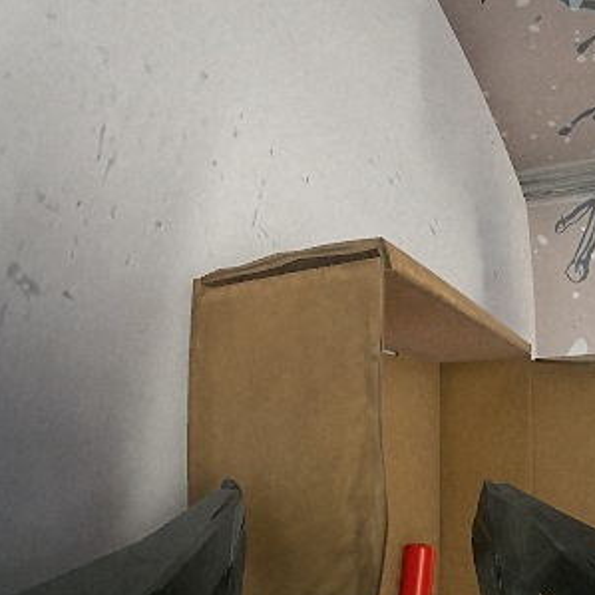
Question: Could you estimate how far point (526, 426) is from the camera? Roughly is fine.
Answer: 0.20m

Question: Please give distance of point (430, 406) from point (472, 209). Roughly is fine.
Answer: 0.19m

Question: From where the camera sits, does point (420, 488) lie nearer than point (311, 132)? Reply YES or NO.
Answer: NO

